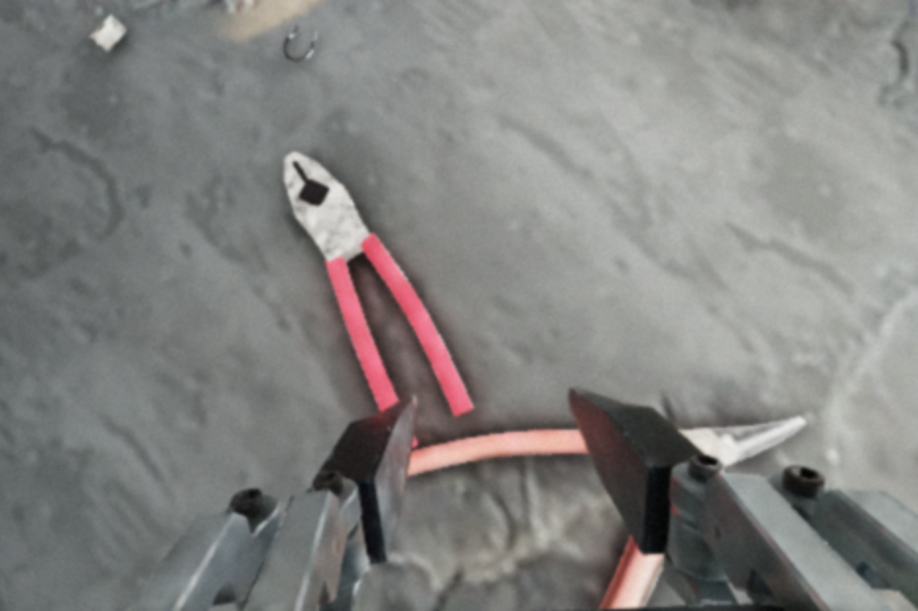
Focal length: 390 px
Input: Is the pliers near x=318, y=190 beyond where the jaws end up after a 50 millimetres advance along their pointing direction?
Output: yep
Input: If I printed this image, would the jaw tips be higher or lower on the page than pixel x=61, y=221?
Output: The jaw tips are lower in the image.
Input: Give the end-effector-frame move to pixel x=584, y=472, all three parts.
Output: In the tool frame, pixel x=584, y=472 is offset from the fingertips by 49 millimetres right, 56 millimetres down and 42 millimetres forward.
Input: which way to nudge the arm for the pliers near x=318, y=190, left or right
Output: For alignment with the pliers near x=318, y=190, the direction of travel is left.
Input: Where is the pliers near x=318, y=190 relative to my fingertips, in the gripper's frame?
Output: In the end effector's own frame, reaching the pliers near x=318, y=190 takes a move of 88 millimetres left, 78 millimetres up and 91 millimetres forward.
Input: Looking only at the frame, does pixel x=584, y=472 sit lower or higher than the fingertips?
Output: Pixel x=584, y=472 is lower in the frame.
